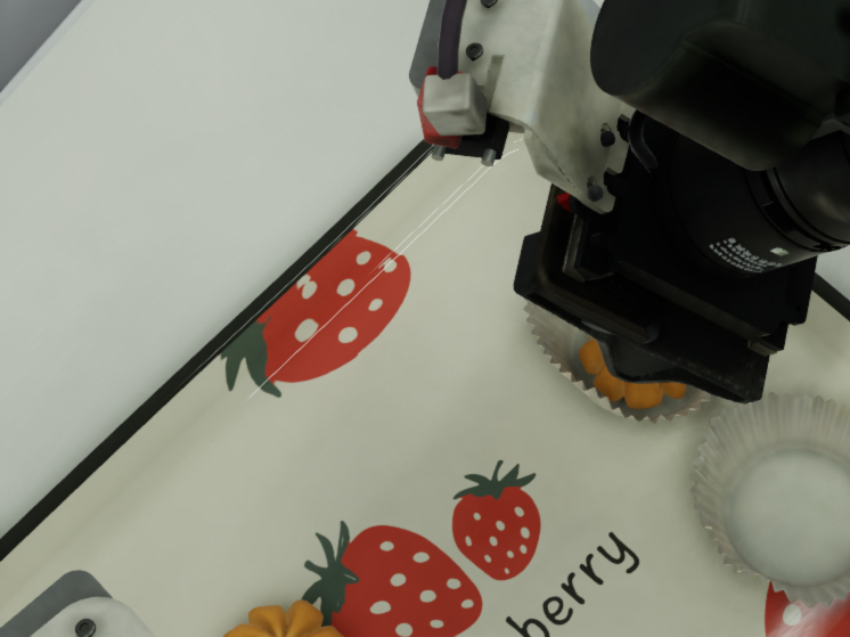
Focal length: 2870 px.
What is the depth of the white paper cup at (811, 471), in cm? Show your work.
Physical span ≈ 7.0 cm
Edges: (757, 575), (846, 405)
Span in pixels = √((846 − 757)² + (575 − 405)²) = 192 px
Distance from the camera = focal length × physical span / span in pixels = 2870 × 7.0 / 192 = 104.6 cm
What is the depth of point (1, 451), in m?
1.082
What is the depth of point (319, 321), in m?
1.098
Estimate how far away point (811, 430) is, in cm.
106.8
